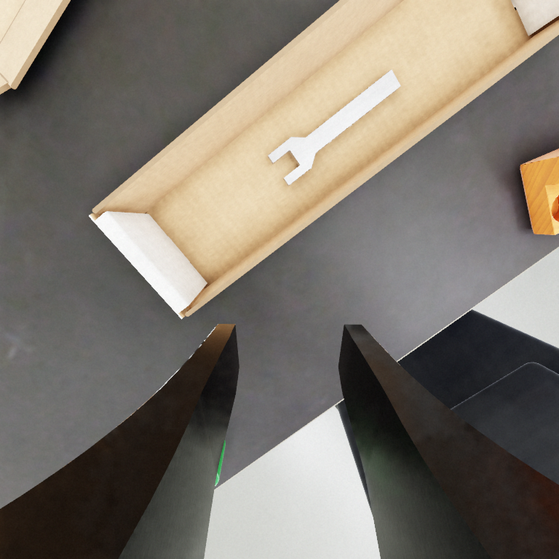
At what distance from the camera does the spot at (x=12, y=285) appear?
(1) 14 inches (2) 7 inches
2
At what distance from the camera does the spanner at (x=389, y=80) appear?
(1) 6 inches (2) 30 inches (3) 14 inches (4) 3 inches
1
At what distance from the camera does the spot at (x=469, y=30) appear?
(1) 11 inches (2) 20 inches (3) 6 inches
3
